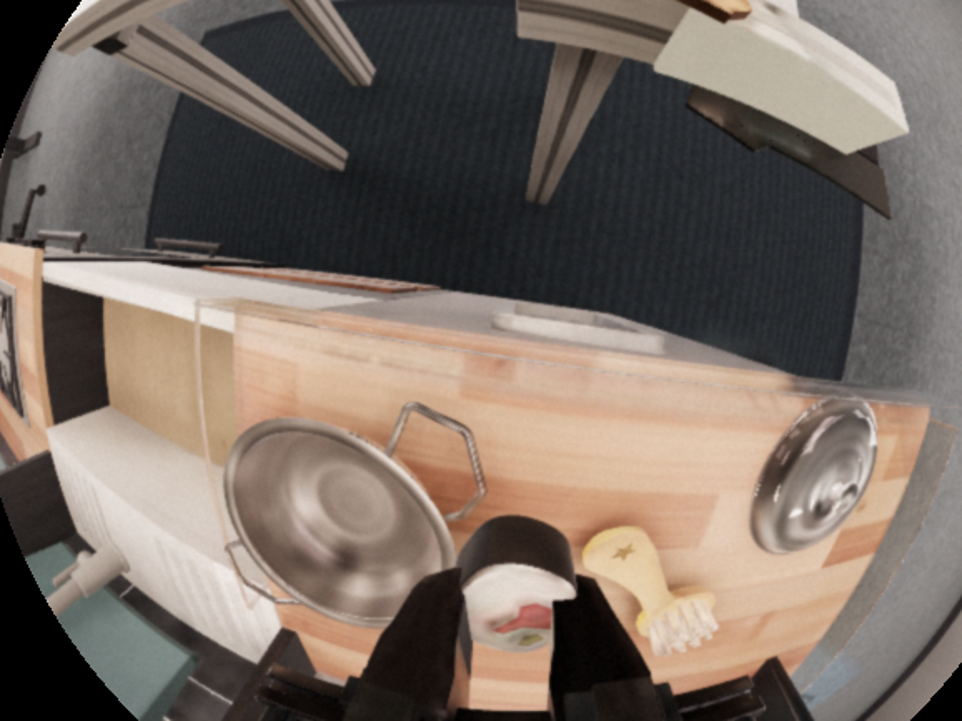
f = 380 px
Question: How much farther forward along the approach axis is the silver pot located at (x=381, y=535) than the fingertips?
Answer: 0.051 m

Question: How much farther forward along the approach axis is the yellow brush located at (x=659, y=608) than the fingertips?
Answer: 0.039 m

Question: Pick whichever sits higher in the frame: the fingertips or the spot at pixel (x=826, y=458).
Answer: the spot at pixel (x=826, y=458)

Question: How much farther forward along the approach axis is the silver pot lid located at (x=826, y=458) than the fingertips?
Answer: 0.044 m

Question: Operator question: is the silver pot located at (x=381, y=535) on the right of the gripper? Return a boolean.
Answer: false

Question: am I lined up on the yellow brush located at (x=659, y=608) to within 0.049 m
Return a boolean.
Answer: false

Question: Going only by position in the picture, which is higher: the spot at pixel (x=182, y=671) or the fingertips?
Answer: the fingertips

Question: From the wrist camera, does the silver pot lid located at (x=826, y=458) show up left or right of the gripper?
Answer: right

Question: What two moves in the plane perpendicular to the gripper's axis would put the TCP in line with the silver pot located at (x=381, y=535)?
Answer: 0.057 m left, 0.025 m down

